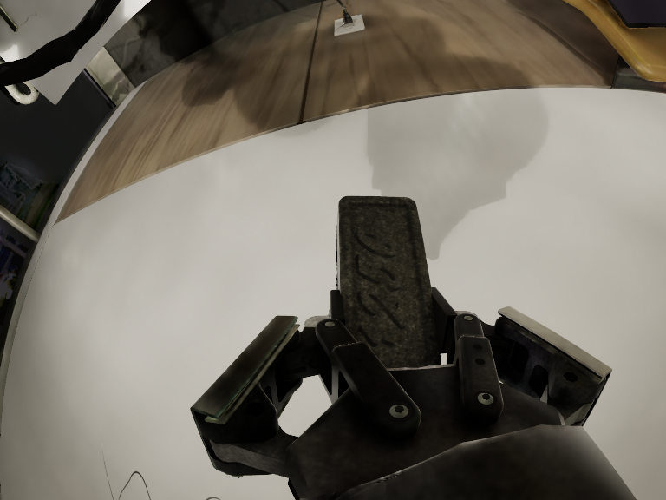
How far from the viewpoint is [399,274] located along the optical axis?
164 mm

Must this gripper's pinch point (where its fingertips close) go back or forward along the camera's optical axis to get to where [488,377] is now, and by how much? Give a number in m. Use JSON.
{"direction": "back", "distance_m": 0.093}

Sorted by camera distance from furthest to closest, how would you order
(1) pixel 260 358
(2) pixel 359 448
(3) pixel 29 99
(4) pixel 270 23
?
(4) pixel 270 23 → (3) pixel 29 99 → (1) pixel 260 358 → (2) pixel 359 448

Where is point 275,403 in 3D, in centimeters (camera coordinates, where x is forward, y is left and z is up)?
(10.2, 2.1, -5.7)

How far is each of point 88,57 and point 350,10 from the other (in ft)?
2.71

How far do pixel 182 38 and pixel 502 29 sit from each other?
1272 millimetres

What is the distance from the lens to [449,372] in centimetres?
9.3

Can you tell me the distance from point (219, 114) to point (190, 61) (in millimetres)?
734

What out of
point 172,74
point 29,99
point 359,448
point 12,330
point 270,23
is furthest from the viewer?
point 172,74

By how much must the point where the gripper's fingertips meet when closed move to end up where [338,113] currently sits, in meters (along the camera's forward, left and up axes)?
(0.301, 0.019, 0.257)

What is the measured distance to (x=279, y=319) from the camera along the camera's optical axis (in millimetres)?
120

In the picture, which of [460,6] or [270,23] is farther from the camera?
[270,23]

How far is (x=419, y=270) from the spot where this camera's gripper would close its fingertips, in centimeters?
2.8

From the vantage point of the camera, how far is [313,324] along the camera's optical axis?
134 mm

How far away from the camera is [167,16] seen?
919 millimetres

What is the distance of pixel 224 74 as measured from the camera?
0.76 m

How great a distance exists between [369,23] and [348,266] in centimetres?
80.0

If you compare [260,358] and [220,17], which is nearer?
[260,358]

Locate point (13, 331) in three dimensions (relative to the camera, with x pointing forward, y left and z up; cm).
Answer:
(54.3, 98.3, -25.0)

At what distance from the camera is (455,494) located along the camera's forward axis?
3.1 cm

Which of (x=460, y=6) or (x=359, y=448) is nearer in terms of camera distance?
(x=359, y=448)

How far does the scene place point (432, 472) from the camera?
0.04m

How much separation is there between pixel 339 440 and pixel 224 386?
0.04 meters

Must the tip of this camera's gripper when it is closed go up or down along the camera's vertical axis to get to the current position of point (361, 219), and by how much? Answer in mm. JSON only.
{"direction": "up", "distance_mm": 48}

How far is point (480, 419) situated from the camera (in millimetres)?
66

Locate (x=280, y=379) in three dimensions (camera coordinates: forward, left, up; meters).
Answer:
(0.119, 0.022, -0.054)

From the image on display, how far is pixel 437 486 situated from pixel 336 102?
540 millimetres
